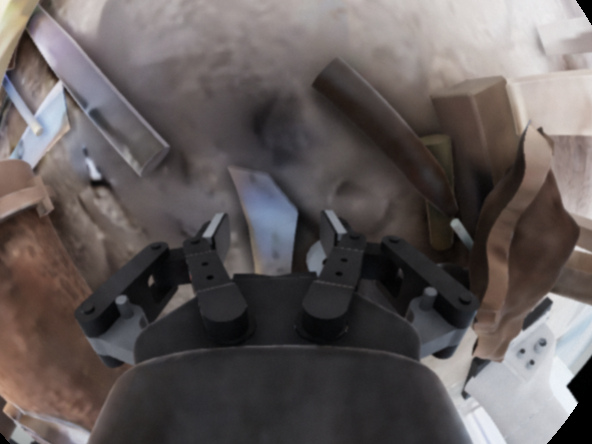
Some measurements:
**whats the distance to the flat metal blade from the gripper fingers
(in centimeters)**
20.7

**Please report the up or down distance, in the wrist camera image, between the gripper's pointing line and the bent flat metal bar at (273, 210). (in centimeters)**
up 0.9

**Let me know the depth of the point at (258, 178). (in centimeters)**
15.2

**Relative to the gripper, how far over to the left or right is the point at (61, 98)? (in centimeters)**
left 16.7

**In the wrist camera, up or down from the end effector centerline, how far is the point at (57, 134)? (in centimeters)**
up 7.2

